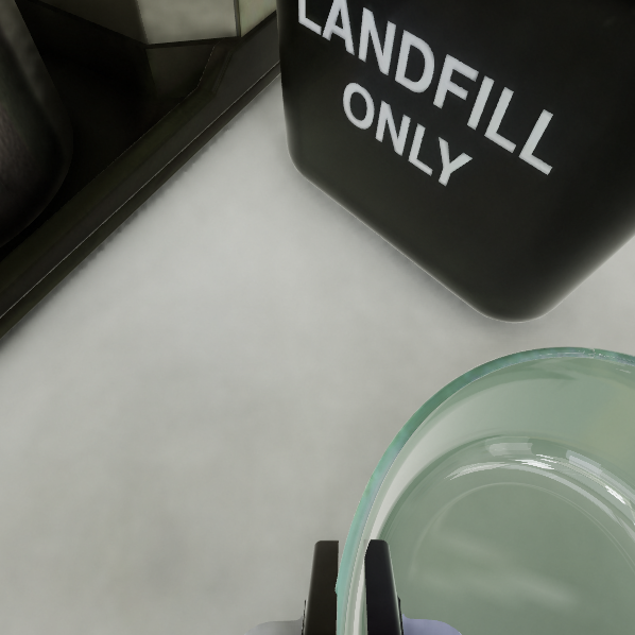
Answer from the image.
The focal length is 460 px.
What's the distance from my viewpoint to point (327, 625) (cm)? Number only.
9.2

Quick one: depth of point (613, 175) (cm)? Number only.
12.3

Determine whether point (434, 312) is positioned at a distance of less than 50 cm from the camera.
Yep

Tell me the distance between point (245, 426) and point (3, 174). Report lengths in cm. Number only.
14.3

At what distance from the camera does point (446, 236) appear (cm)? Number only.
18.9

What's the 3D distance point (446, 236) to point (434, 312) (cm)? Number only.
4.8

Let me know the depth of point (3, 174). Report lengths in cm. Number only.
19.3

